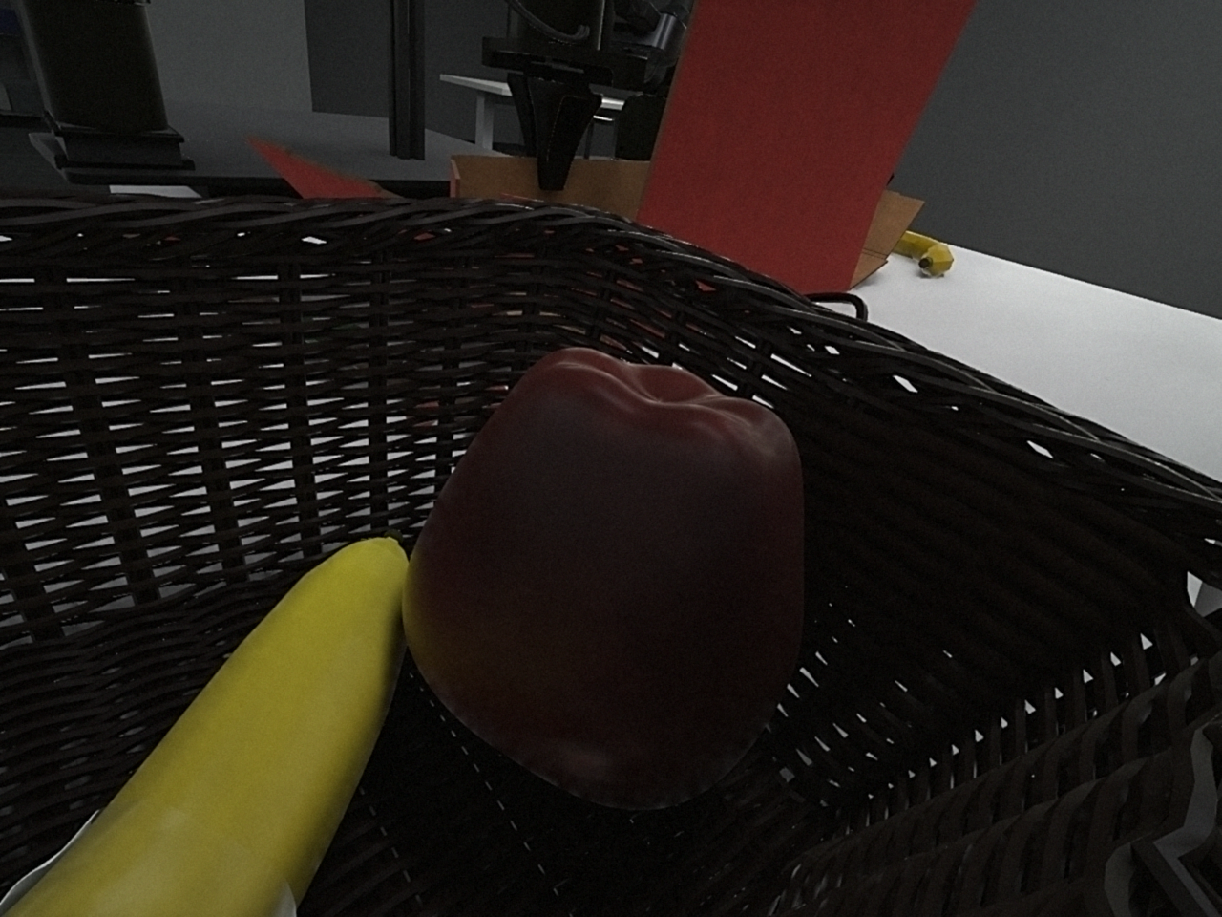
farther item, the black basket at (1024, 598) vs the toy banana at (929, 261): The toy banana.
required jaw opening for the dark red apple at (597, 549): 67 mm.
spatial distance the dark red apple at (597, 549) to the black basket at (1024, 598): 79 mm.
